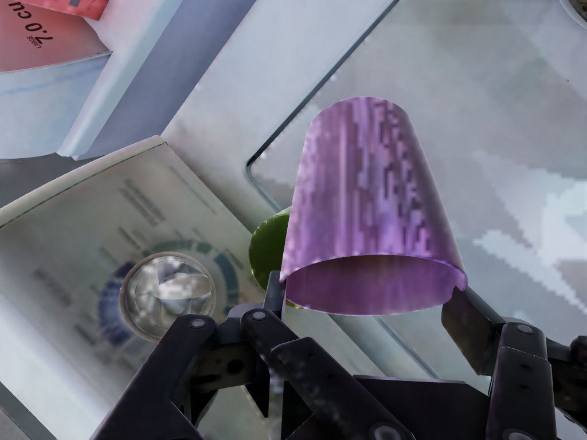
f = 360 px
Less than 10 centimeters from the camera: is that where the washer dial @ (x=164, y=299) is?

nope

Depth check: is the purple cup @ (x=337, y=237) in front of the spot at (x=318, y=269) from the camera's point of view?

yep

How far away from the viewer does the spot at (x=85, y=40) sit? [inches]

13.4 inches

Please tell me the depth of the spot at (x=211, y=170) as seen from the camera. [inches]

13.9 inches

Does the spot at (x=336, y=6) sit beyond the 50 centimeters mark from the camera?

nope

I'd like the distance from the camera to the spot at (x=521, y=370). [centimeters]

8.9 centimeters

